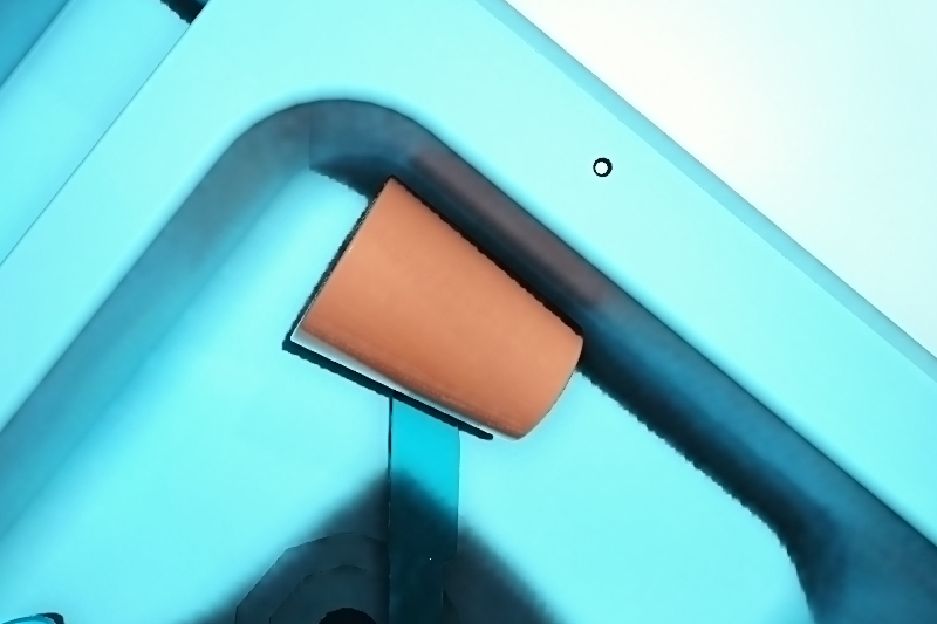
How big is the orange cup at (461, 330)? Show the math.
Actual size ~ 5.4 cm
Endpoints: (340, 256), (562, 392)
Apparent size = sqrt((562 - 340)**2 + (392 - 256)**2) = 260 px
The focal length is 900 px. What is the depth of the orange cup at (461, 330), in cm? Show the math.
Depth = focal length * actual size / apparent size = 900 * 5.4 / 260 = 18.7 cm
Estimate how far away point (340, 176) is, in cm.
20.9
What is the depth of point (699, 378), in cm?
17.7
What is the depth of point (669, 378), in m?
0.202
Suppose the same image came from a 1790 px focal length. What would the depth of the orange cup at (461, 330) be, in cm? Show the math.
Depth = focal length * actual size / apparent size = 1790 * 5.4 / 260 = 37.2 cm
